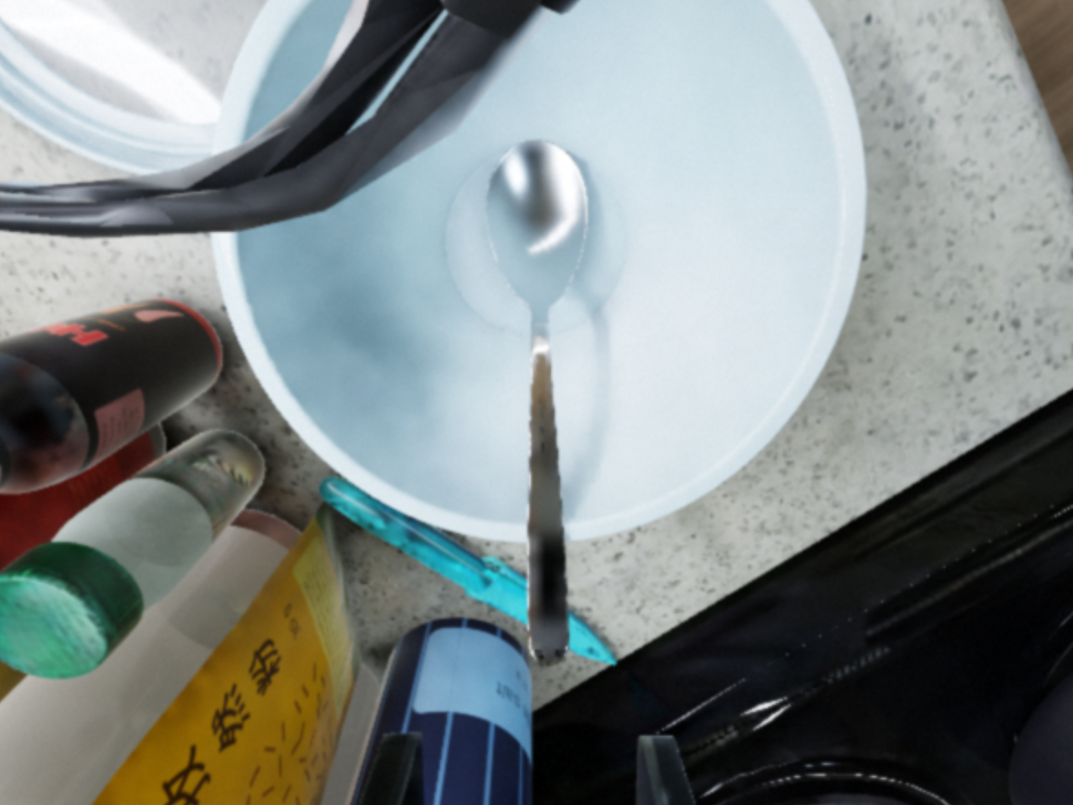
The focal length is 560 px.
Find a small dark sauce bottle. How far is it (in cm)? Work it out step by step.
Location: (13, 397)
Endpoints: (1, 337), (58, 481)
Span in pixels = √((58 − 1)² + (481 − 337)²) = 155 px
Actual span ≈ 4.6 cm
Distance from the camera = focal length × actual span ÷ span in pixels = 560 × 4.6 ÷ 155 = 16.6 cm
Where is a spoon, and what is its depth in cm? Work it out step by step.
Location: (539, 172)
Endpoints: (537, 138), (537, 662)
Span in pixels = 662 − 138 = 524 px
Actual span ≈ 19.4 cm
Distance from the camera = focal length × actual span ÷ span in pixels = 560 × 19.4 ÷ 524 = 20.7 cm
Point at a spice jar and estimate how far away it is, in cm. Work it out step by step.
Location: (208, 495)
Endpoints: (134, 474), (208, 549)
Span in pixels = √((208 − 134)² + (549 − 474)²) = 105 px
Actual span ≈ 4.0 cm
Distance from the camera = focal length × actual span ÷ span in pixels = 560 × 4.0 ÷ 105 = 21.3 cm
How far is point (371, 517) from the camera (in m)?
0.271
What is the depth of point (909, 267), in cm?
24.0
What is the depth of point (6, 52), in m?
0.202
